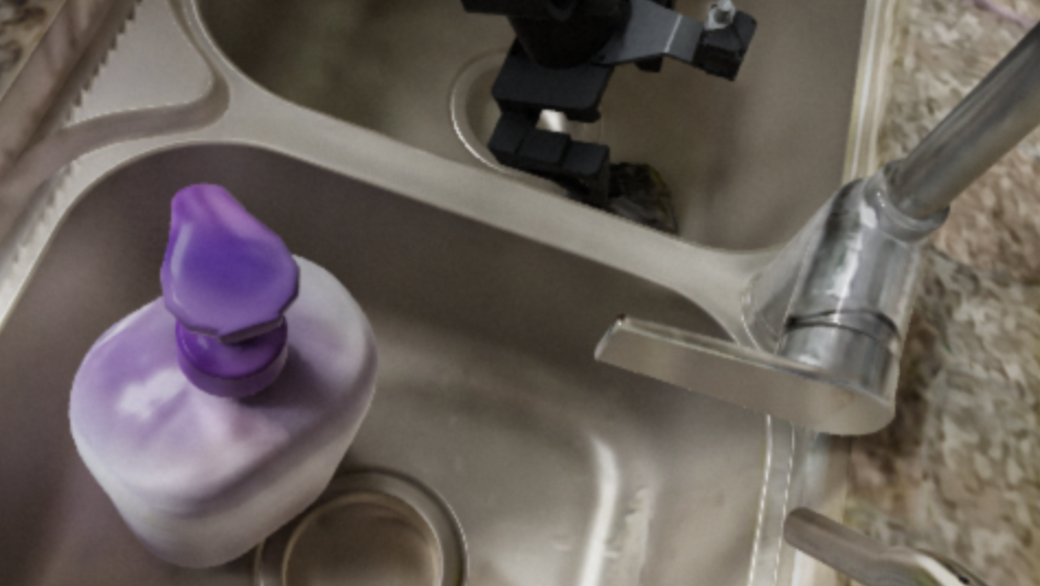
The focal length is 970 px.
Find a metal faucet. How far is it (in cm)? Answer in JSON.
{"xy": [821, 378], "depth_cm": 34.8}
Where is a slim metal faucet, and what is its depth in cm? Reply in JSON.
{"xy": [883, 565], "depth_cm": 19.0}
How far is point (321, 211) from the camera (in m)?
0.48
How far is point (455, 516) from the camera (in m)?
0.56
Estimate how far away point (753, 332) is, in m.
0.47
